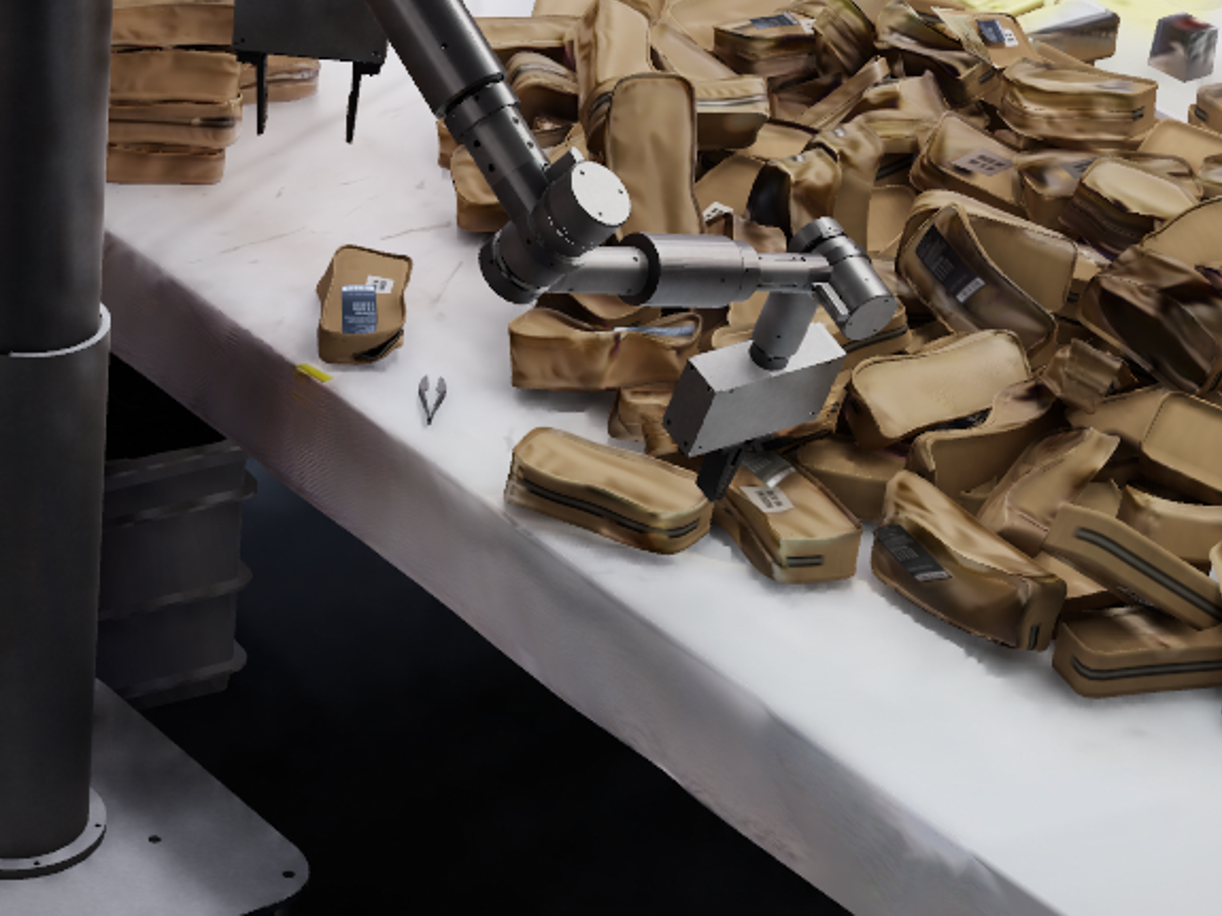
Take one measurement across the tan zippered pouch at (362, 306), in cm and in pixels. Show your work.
True span ≈ 8.5 cm
Opposite edges: (321, 301), (405, 312)
Span in the image = √((405 - 321)² + (312 - 301)²) = 85 px
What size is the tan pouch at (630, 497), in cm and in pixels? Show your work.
True span ≈ 19.1 cm
Opposite edges: (512, 458), (709, 524)
Span in the image = √((709 - 512)² + (524 - 458)²) = 208 px
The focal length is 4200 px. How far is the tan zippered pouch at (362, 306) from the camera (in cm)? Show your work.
Distance from the camera = focal length · true span / span in the image = 4200 · 8.5 / 85 = 420.0 cm
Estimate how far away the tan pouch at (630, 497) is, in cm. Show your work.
Distance from the camera = focal length · true span / span in the image = 4200 · 19.1 / 208 = 385.7 cm
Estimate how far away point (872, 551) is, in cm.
383.4
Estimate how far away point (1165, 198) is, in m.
4.19
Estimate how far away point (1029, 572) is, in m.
3.73
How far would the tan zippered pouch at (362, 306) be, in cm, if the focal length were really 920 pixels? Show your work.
Distance from the camera = focal length · true span / span in the image = 920 · 8.5 / 85 = 92.0 cm
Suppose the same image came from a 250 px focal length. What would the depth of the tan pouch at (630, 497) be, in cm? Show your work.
Distance from the camera = focal length · true span / span in the image = 250 · 19.1 / 208 = 23.0 cm
